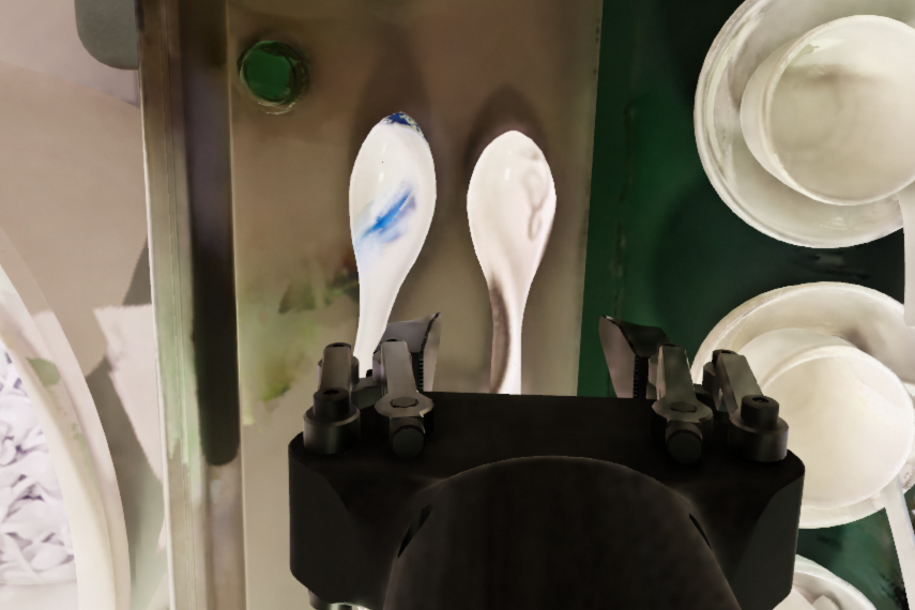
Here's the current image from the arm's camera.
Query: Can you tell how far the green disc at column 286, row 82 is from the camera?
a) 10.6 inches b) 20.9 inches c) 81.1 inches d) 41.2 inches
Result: a) 10.6 inches
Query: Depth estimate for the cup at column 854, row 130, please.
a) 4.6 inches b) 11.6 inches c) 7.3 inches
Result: b) 11.6 inches
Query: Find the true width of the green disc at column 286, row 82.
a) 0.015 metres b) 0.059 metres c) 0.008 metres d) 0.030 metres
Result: d) 0.030 metres
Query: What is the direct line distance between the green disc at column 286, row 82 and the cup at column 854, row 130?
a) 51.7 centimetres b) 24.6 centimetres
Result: b) 24.6 centimetres
